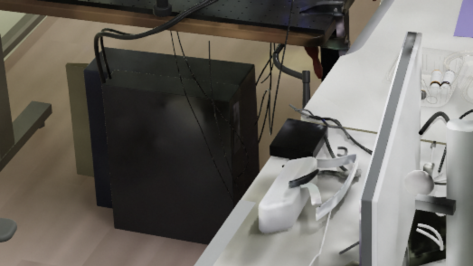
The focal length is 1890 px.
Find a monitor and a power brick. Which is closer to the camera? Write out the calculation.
Monitor: at (389, 199), depth ≈ 319.5 cm
Power brick: at (307, 145), depth ≈ 401.6 cm
Compare the depths: 319.5 < 401.6
Closer: monitor
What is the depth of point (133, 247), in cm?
506.8
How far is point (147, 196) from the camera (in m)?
5.047
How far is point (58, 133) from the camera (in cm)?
559.8
